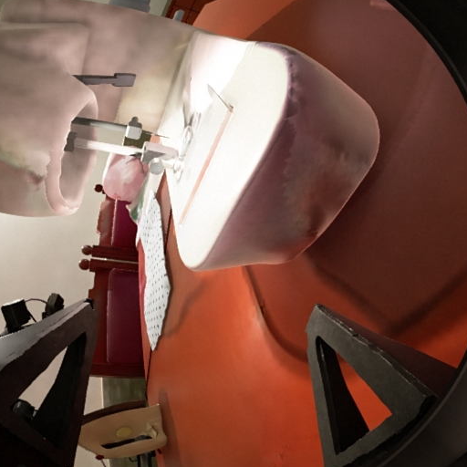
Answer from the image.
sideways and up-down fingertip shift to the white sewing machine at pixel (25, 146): 0.077 m to the left and 0.069 m up.
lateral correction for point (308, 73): 0.038 m to the right.
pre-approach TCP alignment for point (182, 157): 0.014 m to the left and 0.045 m up.
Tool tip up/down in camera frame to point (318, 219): Up.
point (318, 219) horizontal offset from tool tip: 0.059 m to the right.
